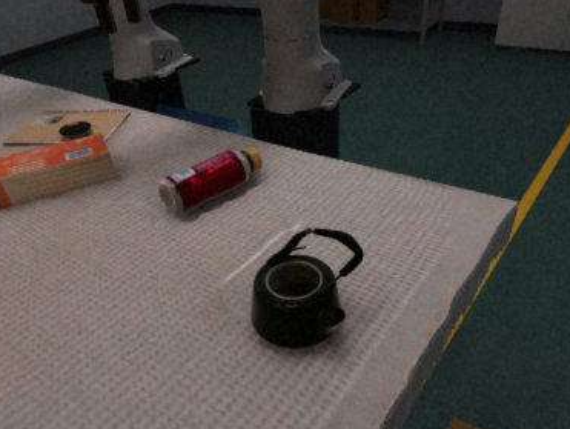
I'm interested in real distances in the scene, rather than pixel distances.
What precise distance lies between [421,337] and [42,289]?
453mm

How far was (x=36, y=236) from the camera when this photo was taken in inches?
26.95

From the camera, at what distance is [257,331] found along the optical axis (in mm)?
493

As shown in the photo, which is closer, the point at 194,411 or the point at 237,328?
the point at 194,411

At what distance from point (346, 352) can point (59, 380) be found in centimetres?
28.9

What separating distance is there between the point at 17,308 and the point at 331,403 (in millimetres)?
388

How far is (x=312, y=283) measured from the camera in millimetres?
548

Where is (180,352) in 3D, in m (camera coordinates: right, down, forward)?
(-0.108, 0.144, 0.490)

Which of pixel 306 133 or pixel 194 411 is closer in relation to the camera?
pixel 194 411

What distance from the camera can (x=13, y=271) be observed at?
62.0 cm

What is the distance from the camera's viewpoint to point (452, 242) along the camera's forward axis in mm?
613

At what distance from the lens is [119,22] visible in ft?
3.859

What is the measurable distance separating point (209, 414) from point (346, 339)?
15.6 cm

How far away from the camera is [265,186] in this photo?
75.7 cm

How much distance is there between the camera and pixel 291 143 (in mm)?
1019

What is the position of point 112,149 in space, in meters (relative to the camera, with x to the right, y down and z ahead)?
(-0.326, -0.122, 0.907)

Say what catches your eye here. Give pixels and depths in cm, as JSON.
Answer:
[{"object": "red bottle", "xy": [235, 168], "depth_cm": 72.2}, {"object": "small black teapot", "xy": [300, 289], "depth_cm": 55.1}, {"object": "orange box", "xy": [28, 182], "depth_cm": 74.6}]

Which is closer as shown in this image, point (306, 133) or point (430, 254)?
point (430, 254)
